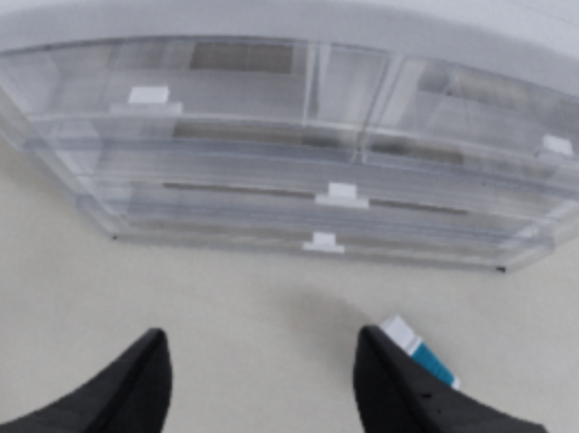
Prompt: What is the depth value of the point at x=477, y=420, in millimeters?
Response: 65 millimeters

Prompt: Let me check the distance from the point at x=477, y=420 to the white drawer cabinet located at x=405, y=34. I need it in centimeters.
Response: 10.2 centimeters

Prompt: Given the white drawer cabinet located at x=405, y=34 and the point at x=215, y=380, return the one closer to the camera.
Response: the white drawer cabinet located at x=405, y=34

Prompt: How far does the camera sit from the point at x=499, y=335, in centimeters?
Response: 30.2 centimeters

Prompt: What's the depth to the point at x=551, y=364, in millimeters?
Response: 293 millimeters

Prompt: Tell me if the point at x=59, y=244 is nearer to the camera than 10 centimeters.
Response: no

